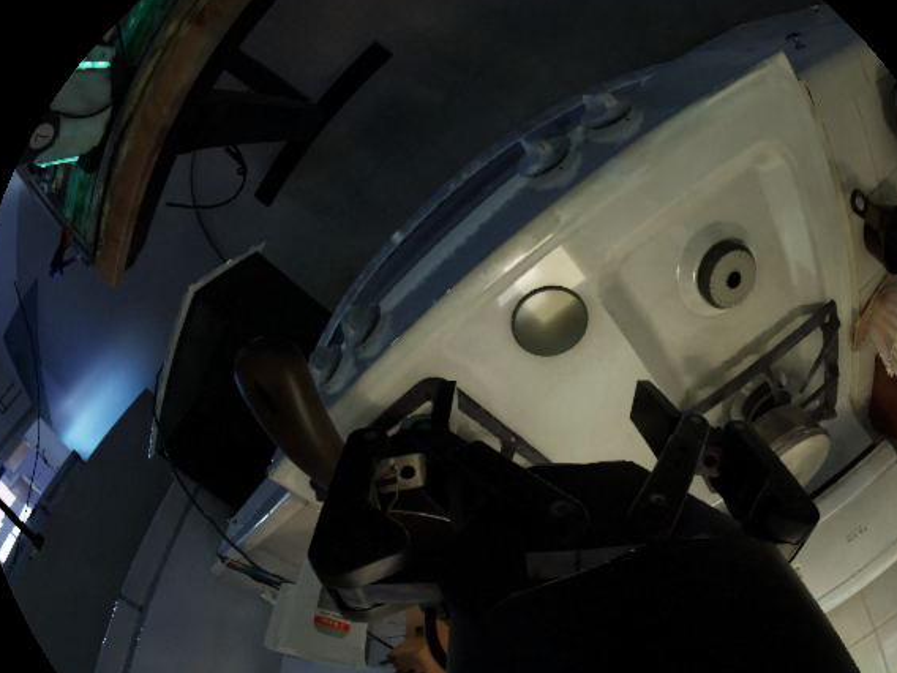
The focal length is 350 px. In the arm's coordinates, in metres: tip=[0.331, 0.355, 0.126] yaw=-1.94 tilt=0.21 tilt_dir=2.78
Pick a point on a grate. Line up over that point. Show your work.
Grate: at (831, 338)
Where the gripper would land: (521, 292)
Offset right in the picture ≈ 0.377 m
Offset up in the picture ≈ -0.015 m
Picture right, in the arm's axes = (cos(yaw), sin(yaw)) = (cos(-1.94), sin(-1.94)) = (-0.361, -0.933)
Picture up, in the arm's axes = (-sin(yaw), cos(yaw)) = (0.933, -0.361)
Move = offset right × picture right + offset up × picture up = 0.377 × (-0.361, -0.933) + (-0.015) × (0.933, -0.361) = (-0.150, -0.346) m
Target = tip + move = (0.331, 0.355) + (-0.150, -0.346) = (0.181, 0.009) m
Length of the move = √((-0.150)² + (-0.346)²) = 0.377 m
Lined up already (within 0.02 m)? 0.377 ≥ 0.02, so no
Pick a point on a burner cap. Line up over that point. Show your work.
Burner cap: at (553, 310)
Where the gripper would land: (521, 292)
Offset right in the picture ≈ 0.027 m
Offset up in the picture ≈ -0.013 m
Picture right, in the arm's axes = (cos(yaw), sin(yaw)) = (cos(-1.94), sin(-1.94)) = (-0.361, -0.933)
Picture up, in the arm's axes = (-sin(yaw), cos(yaw)) = (0.933, -0.361)
Move = offset right × picture right + offset up × picture up = 0.027 × (-0.361, -0.933) + (-0.013) × (0.933, -0.361) = (-0.022, -0.020) m
Target = tip + move = (0.331, 0.355) + (-0.022, -0.020) = (0.309, 0.335) m
Length of the move = √((-0.022)² + (-0.020)²) = 0.030 m
Lined up already (within 0.02 m)? 0.030 ≥ 0.02, so no
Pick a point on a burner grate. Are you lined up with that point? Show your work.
Burner grate: at (512, 441)
Where the gripper would land: (521, 292)
Offset right in the picture ≈ -0.001 m
Offset up in the picture ≈ -0.162 m
Picture right, in the arm's axes = (cos(yaw), sin(yaw)) = (cos(-1.94), sin(-1.94)) = (-0.361, -0.933)
Picture up, in the arm's axes = (-sin(yaw), cos(yaw)) = (0.933, -0.361)
Move = offset right × picture right + offset up × picture up = -0.001 × (-0.361, -0.933) + (-0.162) × (0.933, -0.361) = (-0.151, 0.059) m
Target = tip + move = (0.331, 0.355) + (-0.151, 0.059) = (0.180, 0.414) m
Length of the move = √((-0.151)² + 0.059²) = 0.162 m
Lined up (within 0.02 m)? 0.162 ≥ 0.02, so no
